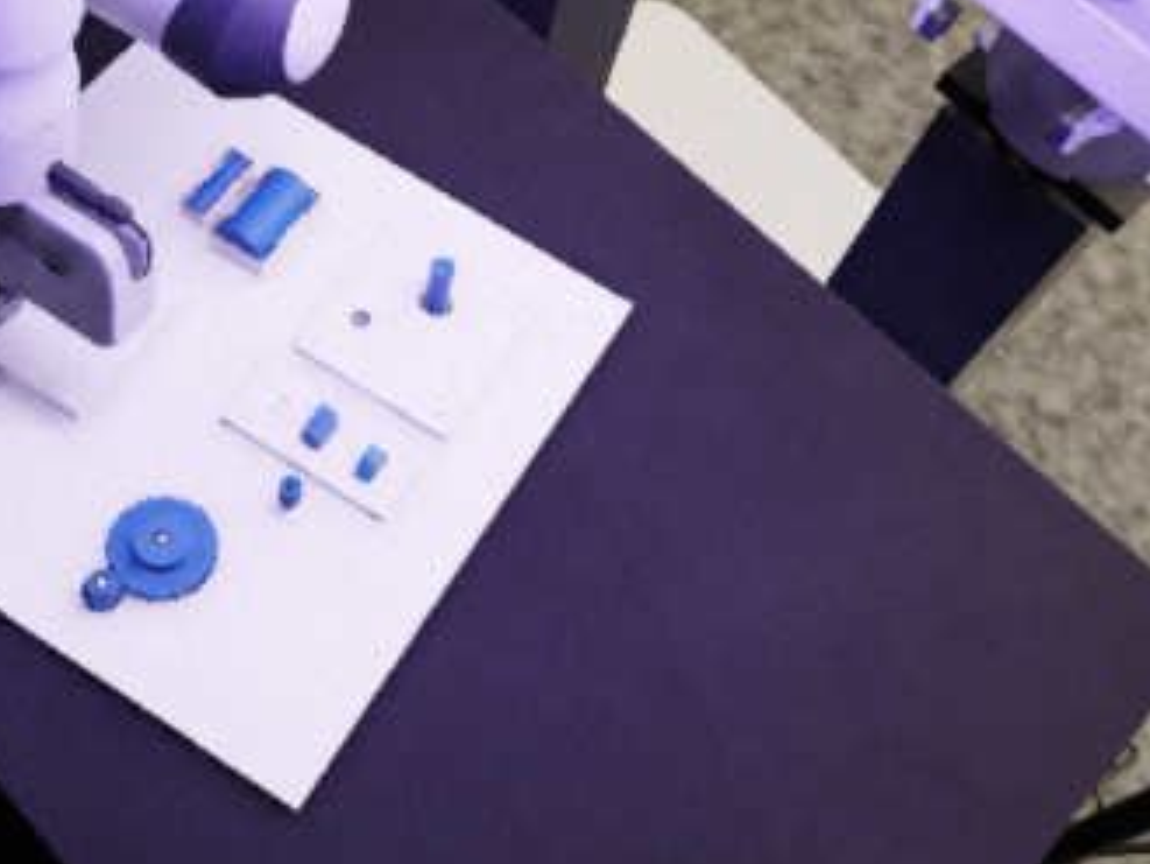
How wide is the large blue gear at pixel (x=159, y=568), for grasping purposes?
Roughly 6.2 centimetres.
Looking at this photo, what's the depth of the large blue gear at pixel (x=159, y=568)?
80.7 centimetres or so.
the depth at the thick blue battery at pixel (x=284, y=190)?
It's roughly 92.9 centimetres from the lens.
